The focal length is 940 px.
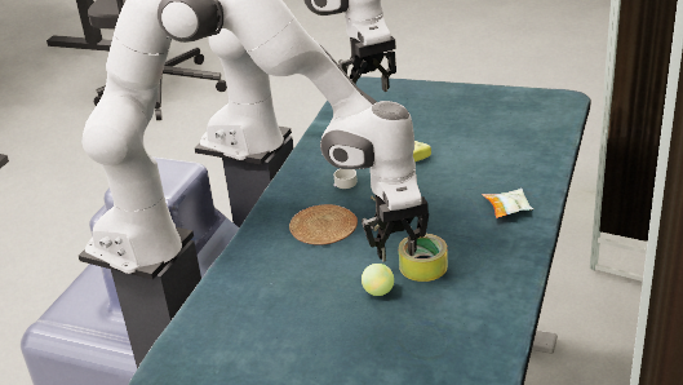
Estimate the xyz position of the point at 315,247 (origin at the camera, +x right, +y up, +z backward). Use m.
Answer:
(-0.057, -0.121, -2.068)

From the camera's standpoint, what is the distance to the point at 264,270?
201.1 centimetres

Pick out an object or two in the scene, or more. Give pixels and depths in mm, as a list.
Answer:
- woven coaster [311,228]: 2123 mm

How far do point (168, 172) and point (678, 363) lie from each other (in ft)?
4.977

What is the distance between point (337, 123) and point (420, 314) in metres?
0.410

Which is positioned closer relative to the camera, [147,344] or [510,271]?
[510,271]

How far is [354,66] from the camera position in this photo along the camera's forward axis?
2252 mm

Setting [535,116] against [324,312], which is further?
[535,116]

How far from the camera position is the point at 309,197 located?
2.241 meters

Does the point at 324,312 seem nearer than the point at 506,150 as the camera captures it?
Yes

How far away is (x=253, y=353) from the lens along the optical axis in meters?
1.793

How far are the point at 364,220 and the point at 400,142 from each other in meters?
0.208

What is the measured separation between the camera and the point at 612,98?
2787mm

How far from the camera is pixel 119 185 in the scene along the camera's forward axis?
193.9 cm

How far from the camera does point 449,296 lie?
6.213 ft

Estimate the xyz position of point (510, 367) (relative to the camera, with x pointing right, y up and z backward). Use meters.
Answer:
(0.305, -0.317, -1.714)

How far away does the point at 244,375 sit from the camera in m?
1.744

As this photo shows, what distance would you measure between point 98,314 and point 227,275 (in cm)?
64.9
